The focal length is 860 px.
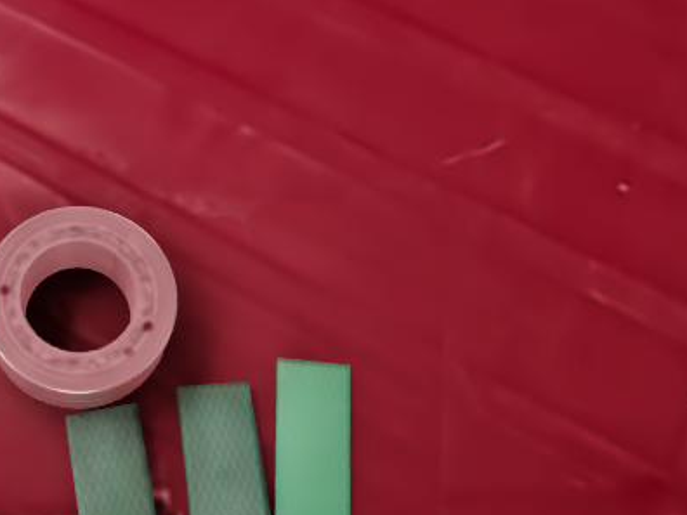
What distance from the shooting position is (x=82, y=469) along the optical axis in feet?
0.569

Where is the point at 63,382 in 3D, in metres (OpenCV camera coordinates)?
(-0.057, 0.025, 0.164)

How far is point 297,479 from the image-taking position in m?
0.188

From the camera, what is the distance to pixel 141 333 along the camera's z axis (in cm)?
17.2

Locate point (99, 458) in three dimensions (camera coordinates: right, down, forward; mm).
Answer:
(-52, 43, 175)

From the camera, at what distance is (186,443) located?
0.182 m

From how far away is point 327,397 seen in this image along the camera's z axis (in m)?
0.196

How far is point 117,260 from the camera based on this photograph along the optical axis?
7.02 inches

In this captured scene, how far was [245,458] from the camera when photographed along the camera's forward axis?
0.185 metres

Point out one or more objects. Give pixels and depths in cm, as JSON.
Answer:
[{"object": "tape roll", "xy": [54, 248], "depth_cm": 17.3}]

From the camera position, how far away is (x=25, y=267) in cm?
16.9
